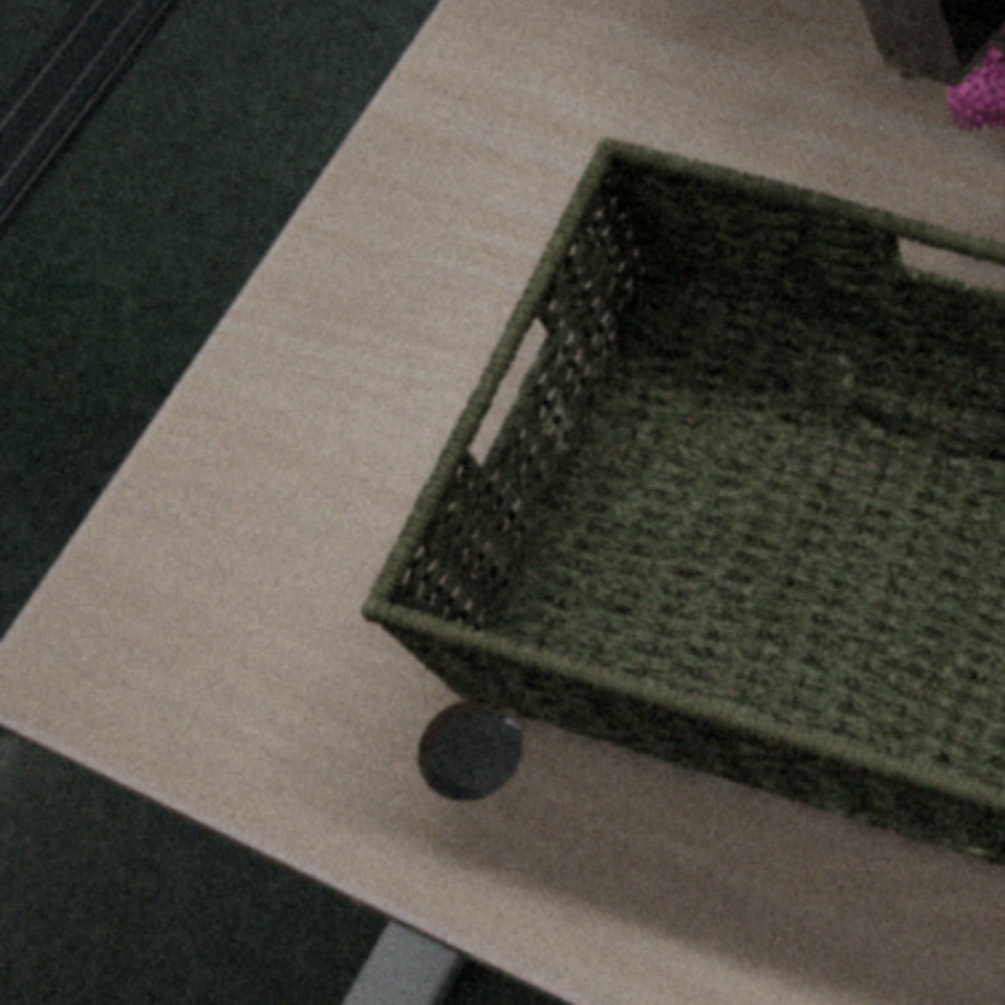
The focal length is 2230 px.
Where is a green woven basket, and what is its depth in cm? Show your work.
Pixel: (818, 241)
Opposite edges: (786, 797), (962, 231)
Size in pixels = sqrt((962 - 786)^2 + (797 - 231)^2) = 593 px
Real size ≈ 26.4 cm
Distance = focal length * real size / size in pixels = 2230 * 26.4 / 593 = 99.3 cm
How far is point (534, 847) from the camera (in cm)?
101.6
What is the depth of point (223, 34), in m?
2.121
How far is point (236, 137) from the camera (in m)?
2.055
